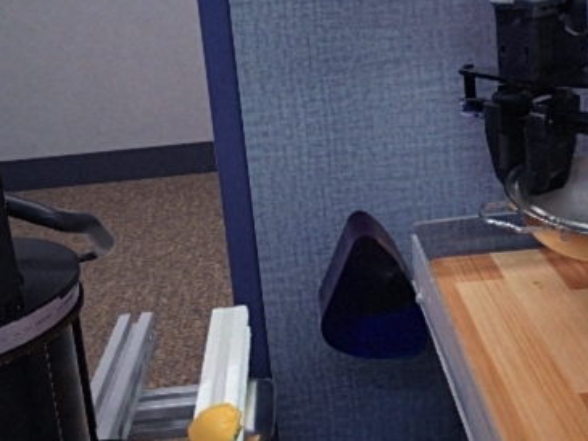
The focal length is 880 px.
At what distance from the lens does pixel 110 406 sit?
0.42 metres

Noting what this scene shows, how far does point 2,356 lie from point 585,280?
341mm

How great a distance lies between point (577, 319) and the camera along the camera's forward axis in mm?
459

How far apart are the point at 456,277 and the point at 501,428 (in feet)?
0.52

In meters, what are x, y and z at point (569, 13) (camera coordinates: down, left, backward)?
(-0.109, -0.146, -0.456)

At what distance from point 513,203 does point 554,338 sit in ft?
0.23

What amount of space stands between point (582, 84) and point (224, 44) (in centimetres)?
22.1

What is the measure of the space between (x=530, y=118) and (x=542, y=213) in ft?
0.18

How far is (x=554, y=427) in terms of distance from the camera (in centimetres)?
37.2

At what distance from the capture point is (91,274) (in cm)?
204.8

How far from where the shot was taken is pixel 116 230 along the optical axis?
232.4cm

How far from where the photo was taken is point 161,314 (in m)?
1.80

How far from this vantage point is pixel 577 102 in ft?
1.52

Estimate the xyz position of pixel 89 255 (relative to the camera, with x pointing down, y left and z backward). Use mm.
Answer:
(16, 95, -416)

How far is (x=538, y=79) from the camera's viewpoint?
0.45 metres

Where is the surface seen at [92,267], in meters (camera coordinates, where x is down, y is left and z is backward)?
(0.108, 0.467, -2.086)

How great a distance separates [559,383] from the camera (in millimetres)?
403
